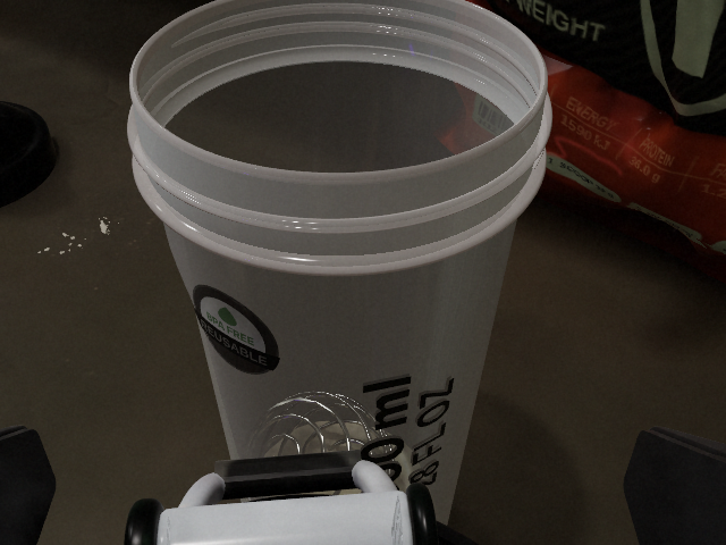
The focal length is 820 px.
[request] camera to the spot at (568, 353) distance pls
[reply] 367 mm
[request] how far apart the spot at (0, 287) and the spot at (297, 538)
[reply] 335 mm
[request] Work out how far the spot at (297, 538) is from the camera's viewpoint.
[reply] 109 mm
